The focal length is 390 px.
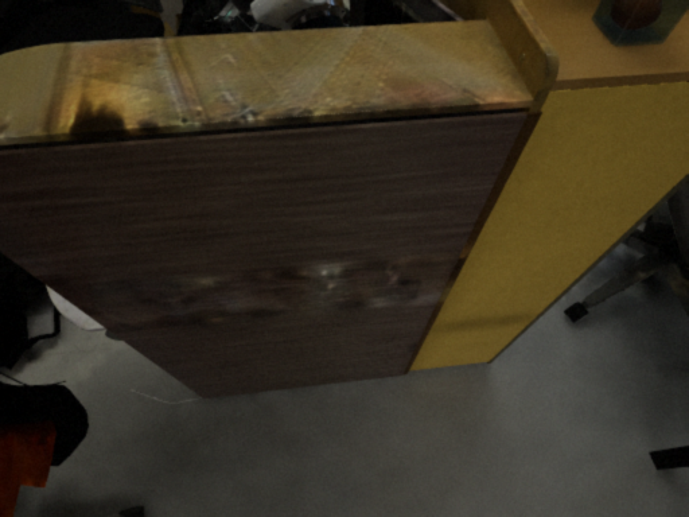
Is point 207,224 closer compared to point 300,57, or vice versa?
point 300,57

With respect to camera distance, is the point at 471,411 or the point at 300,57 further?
the point at 471,411

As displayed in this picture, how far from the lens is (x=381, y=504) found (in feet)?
3.450

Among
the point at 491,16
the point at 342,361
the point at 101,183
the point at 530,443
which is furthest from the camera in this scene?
the point at 530,443

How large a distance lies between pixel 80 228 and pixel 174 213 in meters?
0.114

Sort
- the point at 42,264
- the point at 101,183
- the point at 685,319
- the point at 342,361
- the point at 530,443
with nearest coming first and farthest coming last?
the point at 101,183 < the point at 42,264 < the point at 342,361 < the point at 530,443 < the point at 685,319

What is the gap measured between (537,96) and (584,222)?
294 millimetres

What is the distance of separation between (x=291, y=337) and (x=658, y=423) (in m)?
1.131

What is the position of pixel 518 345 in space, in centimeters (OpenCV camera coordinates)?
(56.8, 28.3, 128.3)

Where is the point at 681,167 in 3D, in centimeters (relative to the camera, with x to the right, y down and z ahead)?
(43.8, -11.8, 51.2)

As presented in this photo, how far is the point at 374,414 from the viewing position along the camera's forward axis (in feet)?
3.841

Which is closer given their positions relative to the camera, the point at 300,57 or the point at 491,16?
the point at 300,57

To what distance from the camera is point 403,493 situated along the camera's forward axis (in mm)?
1065

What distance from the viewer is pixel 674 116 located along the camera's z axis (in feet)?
1.422

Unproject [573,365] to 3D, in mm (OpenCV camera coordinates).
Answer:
(727, 339, 1249)

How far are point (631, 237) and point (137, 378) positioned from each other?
1.671 metres

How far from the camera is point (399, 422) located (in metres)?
1.159

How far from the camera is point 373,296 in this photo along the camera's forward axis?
28.37 inches

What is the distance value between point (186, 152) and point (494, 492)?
1.148 m

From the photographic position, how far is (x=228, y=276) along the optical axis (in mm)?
600

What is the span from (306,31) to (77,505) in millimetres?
1280

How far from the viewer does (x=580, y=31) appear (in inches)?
16.60

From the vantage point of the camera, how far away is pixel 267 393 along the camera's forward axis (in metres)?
1.200
